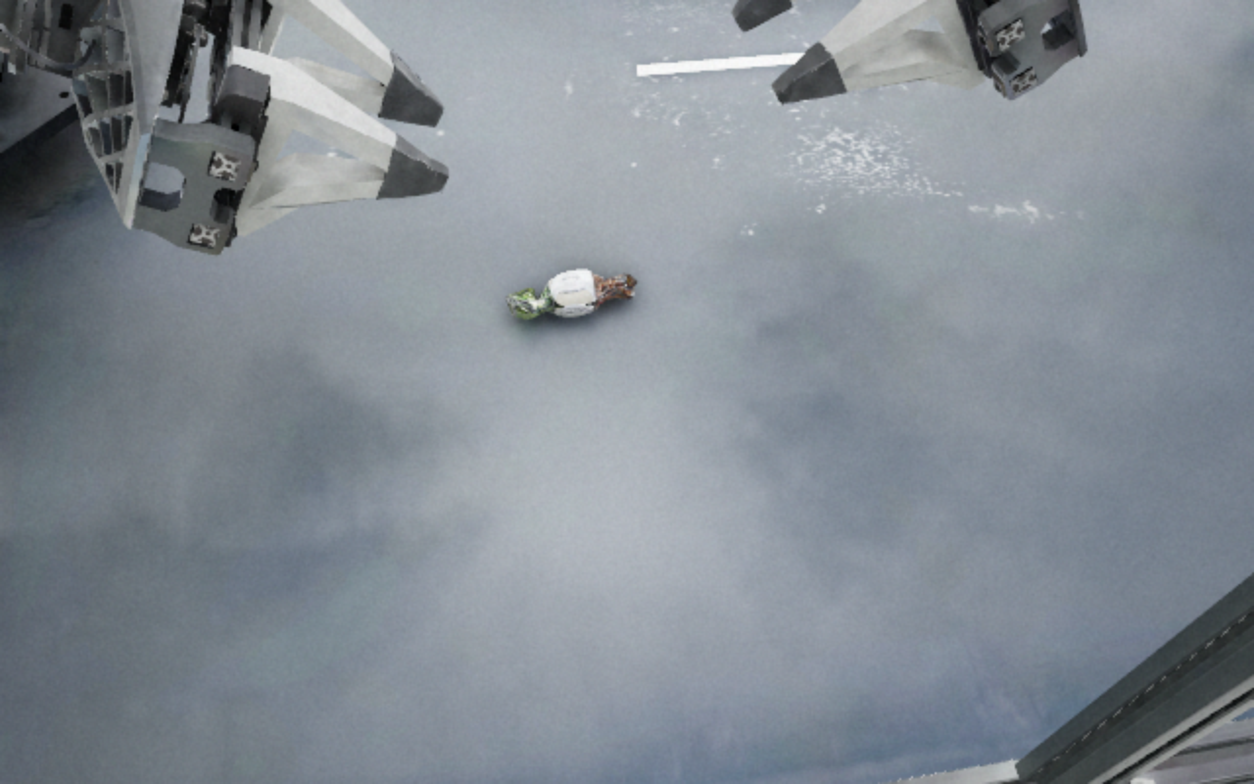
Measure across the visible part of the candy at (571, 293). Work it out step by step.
Actual size ≈ 6.1 cm
Endpoints: (511, 314), (630, 274)
Apparent size = √((630 - 511)² + (314 - 274)²) = 126 px
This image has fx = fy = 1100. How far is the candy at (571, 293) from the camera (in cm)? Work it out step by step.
Distance = focal length · actual size / apparent size = 1100 · 6.1 / 126 = 53.3 cm
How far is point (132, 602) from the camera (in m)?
0.444
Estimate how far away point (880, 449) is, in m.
0.503
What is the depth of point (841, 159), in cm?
60.6
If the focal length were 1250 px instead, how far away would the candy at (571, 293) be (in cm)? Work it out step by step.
Distance = focal length · actual size / apparent size = 1250 · 6.1 / 126 = 60.5 cm
